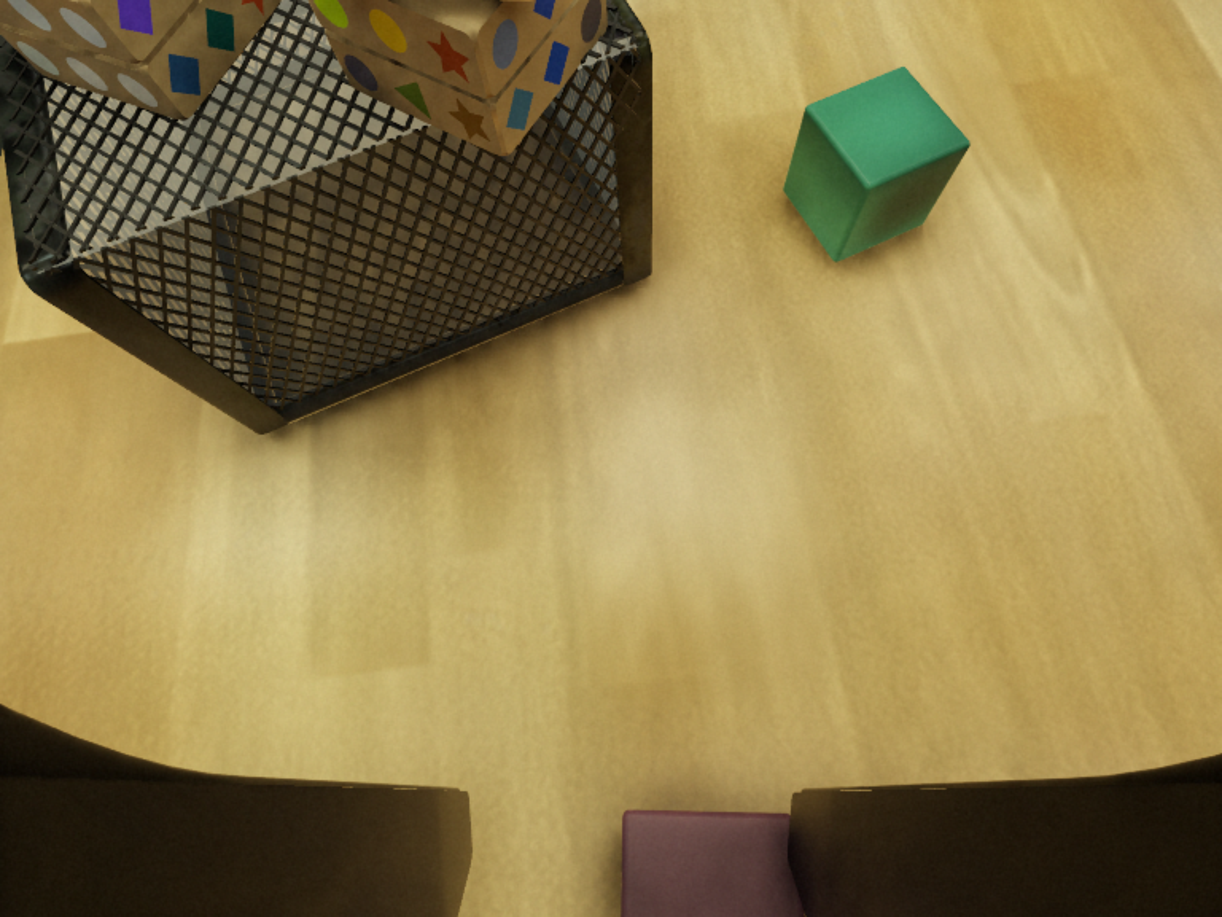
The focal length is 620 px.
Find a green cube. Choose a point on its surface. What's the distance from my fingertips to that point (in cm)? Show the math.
Where the fingertips would meet: at (629, 821), depth ≈ 9.0 cm
Green cube: at (882, 152), depth ≈ 13.2 cm
Forward = object depth - fingertip depth = 13.2 - 9.0 = 4.2 cm
Right of the fingertips ≈ 5.5 cm
Down from the fingertips ≈ -11.7 cm
Straight-line distance = √(forward² + right² + down²) = √(4.2² + 5.5² + (-11.7)²) = 13.6 cm
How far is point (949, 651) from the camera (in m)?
0.12
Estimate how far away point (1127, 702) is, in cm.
11.9
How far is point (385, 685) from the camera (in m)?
0.13
